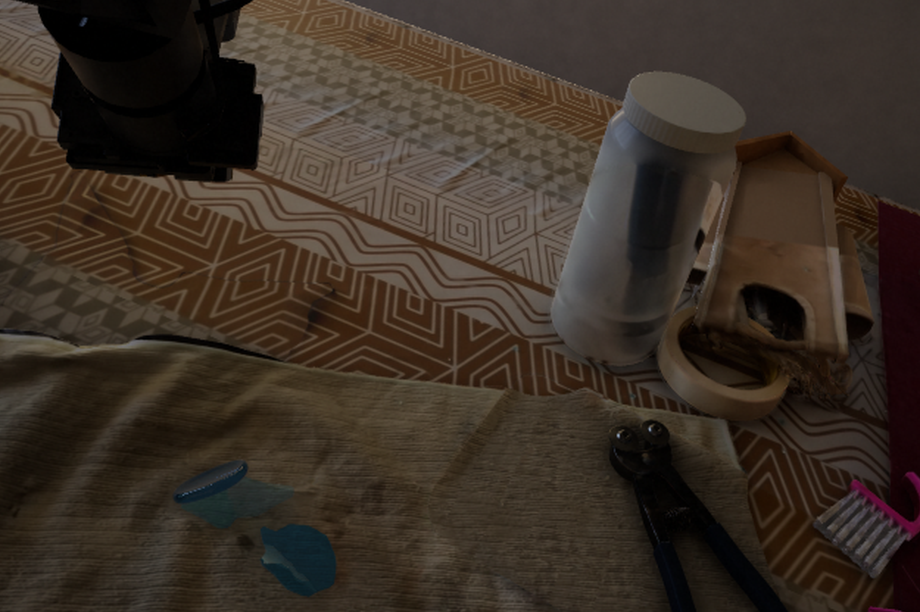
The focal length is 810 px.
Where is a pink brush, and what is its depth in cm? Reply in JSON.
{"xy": [872, 521], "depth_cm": 54.7}
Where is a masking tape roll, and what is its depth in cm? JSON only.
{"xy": [695, 389], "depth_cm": 60.0}
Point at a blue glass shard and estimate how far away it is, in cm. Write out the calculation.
Pixel: (292, 548)
Edges: (260, 560), (335, 560)
Span in the image = 335 - 260 = 75 px
Physical span ~ 3.9 cm
Distance from the camera = focal length * physical span / span in the image = 810 * 3.9 / 75 = 42.1 cm
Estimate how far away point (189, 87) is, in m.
0.392
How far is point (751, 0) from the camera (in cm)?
201.0
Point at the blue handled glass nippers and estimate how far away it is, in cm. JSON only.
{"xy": [639, 465], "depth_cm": 53.2}
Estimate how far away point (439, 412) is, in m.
0.548
